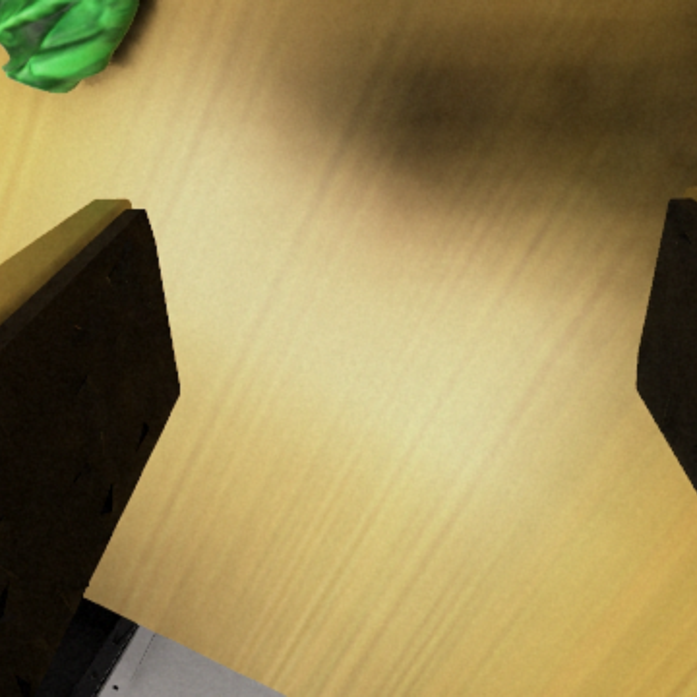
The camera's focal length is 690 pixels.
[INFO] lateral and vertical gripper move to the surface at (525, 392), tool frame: Right by 0.034 metres, down by 0.063 metres
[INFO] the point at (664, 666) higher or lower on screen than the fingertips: Lower
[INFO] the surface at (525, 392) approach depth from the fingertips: 0.080 metres
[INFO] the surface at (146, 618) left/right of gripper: Left
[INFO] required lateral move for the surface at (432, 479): Right
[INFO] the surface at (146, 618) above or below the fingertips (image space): Below
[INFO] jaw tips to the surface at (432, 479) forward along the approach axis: 0.077 metres
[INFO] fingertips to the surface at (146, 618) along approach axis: 0.074 metres
